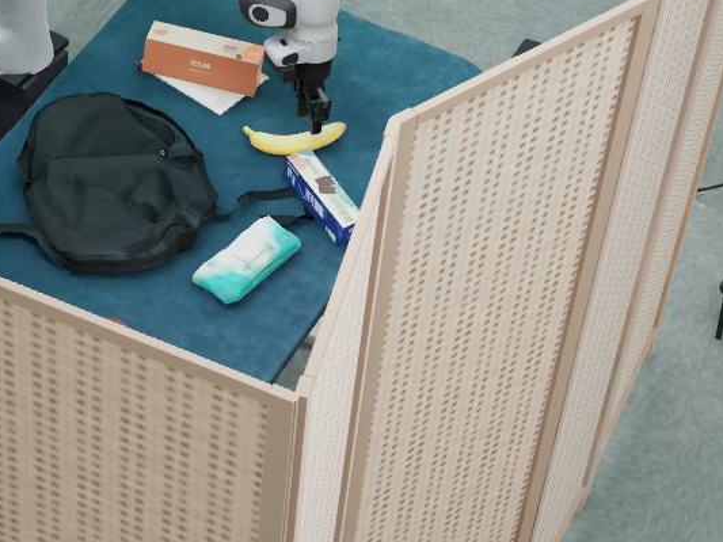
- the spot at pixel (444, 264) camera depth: 3.53 meters.
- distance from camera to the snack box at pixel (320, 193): 4.43 meters.
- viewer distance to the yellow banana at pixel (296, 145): 4.54 meters.
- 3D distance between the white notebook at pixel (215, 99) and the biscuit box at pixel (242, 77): 0.07 meters.
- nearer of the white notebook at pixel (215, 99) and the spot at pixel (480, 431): The spot at pixel (480, 431).
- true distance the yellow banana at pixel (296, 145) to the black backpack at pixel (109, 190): 0.38 meters.
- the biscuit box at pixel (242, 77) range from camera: 4.64 meters.
